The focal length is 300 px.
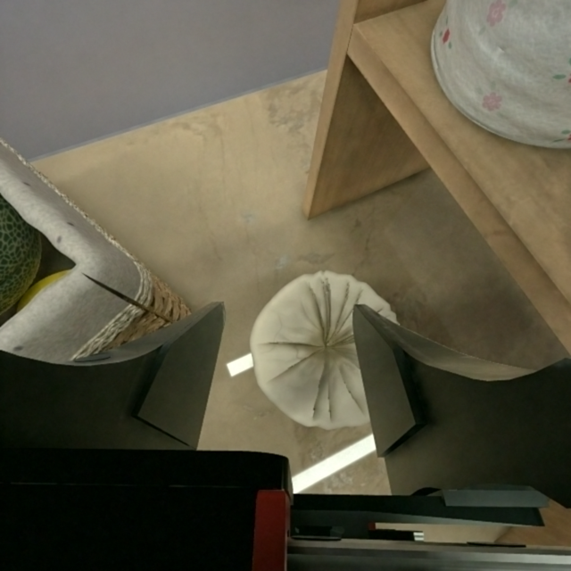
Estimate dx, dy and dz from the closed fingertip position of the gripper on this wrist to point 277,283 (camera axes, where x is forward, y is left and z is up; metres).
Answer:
(0.196, 0.010, 0.009)

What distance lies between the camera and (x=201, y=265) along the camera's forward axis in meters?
0.343

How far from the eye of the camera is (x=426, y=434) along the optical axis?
72 mm

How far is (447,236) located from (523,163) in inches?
9.68

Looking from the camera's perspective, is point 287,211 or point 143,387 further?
point 287,211

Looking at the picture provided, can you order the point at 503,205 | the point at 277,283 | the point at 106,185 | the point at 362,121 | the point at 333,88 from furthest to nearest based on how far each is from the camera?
the point at 106,185 > the point at 277,283 > the point at 362,121 > the point at 333,88 > the point at 503,205

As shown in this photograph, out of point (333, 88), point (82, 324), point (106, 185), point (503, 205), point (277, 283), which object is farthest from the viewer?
point (106, 185)

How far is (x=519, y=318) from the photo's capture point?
1.121 feet

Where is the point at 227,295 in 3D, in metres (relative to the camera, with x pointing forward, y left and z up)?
(0.334, 0.066, -0.012)

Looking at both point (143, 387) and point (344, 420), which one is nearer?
point (143, 387)

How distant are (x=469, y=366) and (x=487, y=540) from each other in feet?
1.115

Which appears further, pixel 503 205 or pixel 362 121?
pixel 362 121

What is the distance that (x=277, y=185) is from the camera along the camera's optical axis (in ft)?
1.241

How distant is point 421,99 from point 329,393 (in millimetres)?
182

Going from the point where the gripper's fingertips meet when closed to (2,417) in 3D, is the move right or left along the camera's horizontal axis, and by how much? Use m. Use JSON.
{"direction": "left", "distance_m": 0.039}

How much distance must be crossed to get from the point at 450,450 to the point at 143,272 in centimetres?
18.4

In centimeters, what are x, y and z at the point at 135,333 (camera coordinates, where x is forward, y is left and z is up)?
(22.1, 11.2, -3.5)

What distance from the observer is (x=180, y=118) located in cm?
40.1

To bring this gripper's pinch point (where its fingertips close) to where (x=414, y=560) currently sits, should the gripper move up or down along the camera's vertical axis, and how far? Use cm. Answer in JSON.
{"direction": "down", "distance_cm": 2.1}

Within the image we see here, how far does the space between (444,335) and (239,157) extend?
330 mm

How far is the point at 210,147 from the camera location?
390 mm

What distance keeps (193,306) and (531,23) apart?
1.034 feet

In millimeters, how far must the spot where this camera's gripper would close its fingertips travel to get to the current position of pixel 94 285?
99

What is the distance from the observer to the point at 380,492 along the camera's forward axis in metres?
0.286

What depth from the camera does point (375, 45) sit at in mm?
156

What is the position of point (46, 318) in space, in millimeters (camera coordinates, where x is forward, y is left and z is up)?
(144, 115, -16)

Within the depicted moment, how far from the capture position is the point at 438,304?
34.2 cm
